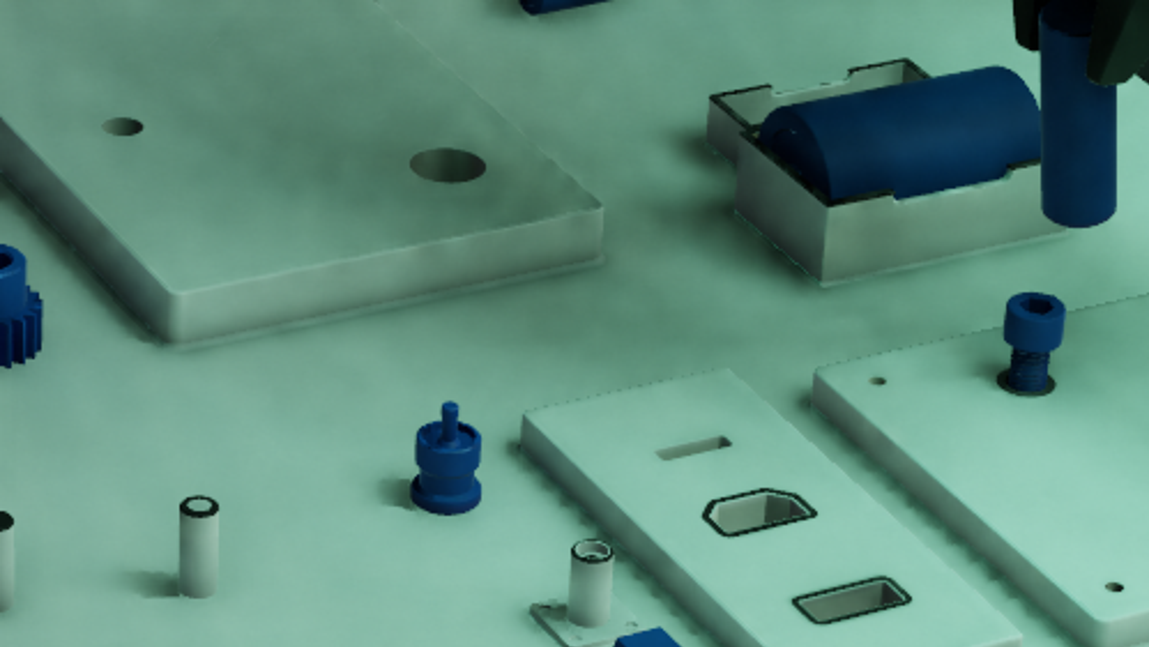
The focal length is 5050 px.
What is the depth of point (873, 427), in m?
1.05
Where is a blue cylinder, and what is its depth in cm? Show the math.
Location: (1076, 146)
Endpoints: (1041, 114), (1116, 113)
Apparent size = sqrt((1116 - 1041)^2 + (114 - 113)^2) = 75 px
True size ≈ 1.6 cm
Distance from the camera = focal length * true size / apparent size = 5050 * 1.6 / 75 = 107.7 cm
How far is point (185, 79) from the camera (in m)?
1.15
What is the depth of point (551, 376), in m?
1.07
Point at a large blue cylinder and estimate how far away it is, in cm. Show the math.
Location: (993, 102)
Endpoints: (891, 85), (912, 197)
Apparent size = sqrt((912 - 891)^2 + (197 - 85)^2) = 114 px
True size ≈ 2.7 cm
Distance from the camera = focal length * true size / apparent size = 5050 * 2.7 / 114 = 119.6 cm
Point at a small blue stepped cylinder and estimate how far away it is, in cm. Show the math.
Location: (450, 463)
Endpoints: (445, 403), (445, 515)
Apparent size = 515 - 403 = 112 px
True size ≈ 2.3 cm
Distance from the camera = focal length * true size / apparent size = 5050 * 2.3 / 112 = 103.7 cm
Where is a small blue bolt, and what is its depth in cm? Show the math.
Location: (1030, 348)
Endpoints: (1035, 292), (1035, 390)
Apparent size = 390 - 292 = 98 px
True size ≈ 2.1 cm
Distance from the camera = focal length * true size / apparent size = 5050 * 2.1 / 98 = 108.2 cm
